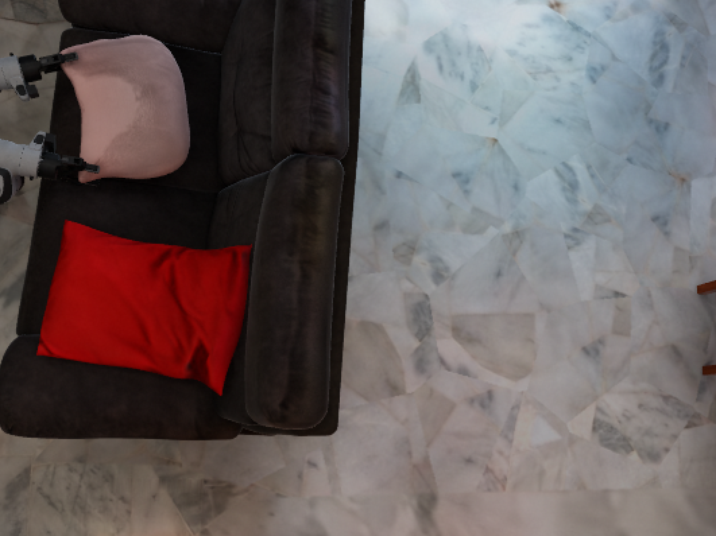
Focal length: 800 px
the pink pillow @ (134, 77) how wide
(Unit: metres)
0.30
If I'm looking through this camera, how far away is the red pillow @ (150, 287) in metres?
2.23
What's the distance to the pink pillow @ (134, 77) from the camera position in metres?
2.27
